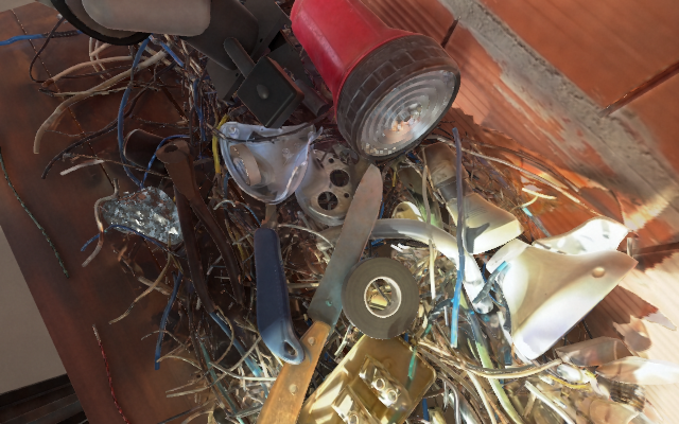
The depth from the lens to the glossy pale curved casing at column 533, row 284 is 24.0 cm.
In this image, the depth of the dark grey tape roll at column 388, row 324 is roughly 23.1 cm.
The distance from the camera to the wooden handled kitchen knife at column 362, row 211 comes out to 27.2 cm.
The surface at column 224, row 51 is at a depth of 23.3 cm.
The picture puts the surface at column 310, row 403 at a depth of 22.9 cm.
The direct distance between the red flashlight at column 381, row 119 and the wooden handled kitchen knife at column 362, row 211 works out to 9.3 cm.
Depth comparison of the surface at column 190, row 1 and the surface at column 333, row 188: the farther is the surface at column 333, row 188.
